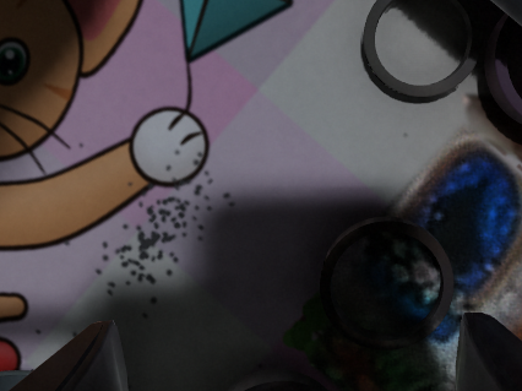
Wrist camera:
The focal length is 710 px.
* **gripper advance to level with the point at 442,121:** 2 inches
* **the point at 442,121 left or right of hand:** right
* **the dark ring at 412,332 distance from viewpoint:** 5 inches
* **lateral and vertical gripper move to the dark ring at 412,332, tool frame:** right: 1 inch, then down: 1 inch
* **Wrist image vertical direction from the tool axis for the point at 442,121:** up
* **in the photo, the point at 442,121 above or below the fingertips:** above
